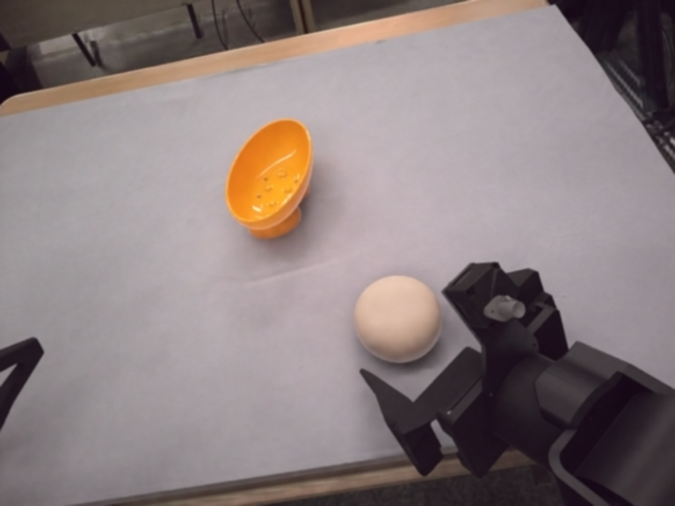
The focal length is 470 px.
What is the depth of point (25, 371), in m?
0.29
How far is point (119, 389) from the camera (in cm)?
39.9
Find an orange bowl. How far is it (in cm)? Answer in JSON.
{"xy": [255, 193], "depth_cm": 46.7}
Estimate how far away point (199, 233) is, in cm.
48.1
